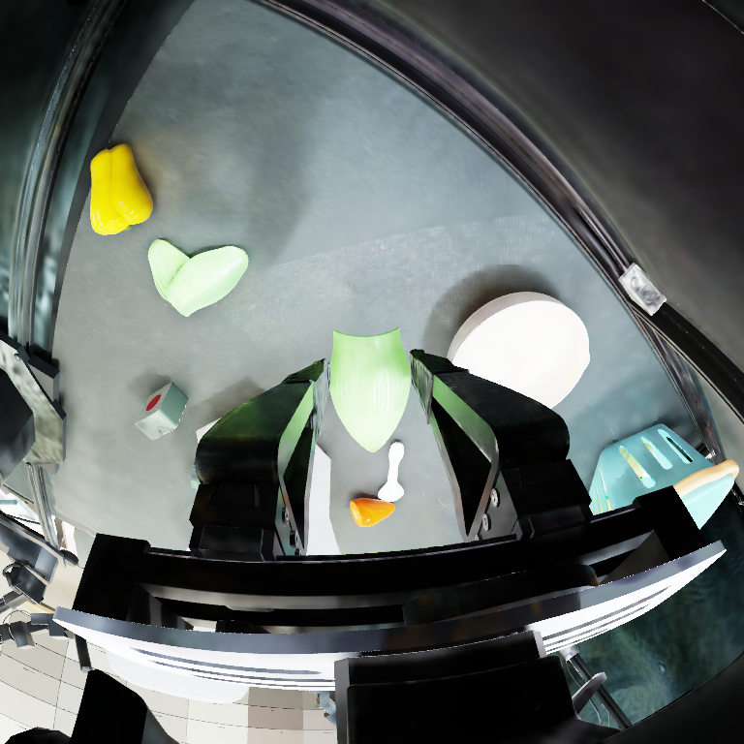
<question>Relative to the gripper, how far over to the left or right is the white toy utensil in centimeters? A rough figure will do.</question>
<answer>Right: 2 centimetres</answer>
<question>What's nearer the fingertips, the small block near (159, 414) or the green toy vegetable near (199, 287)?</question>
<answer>The green toy vegetable</answer>
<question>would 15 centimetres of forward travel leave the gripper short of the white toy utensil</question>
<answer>No</answer>
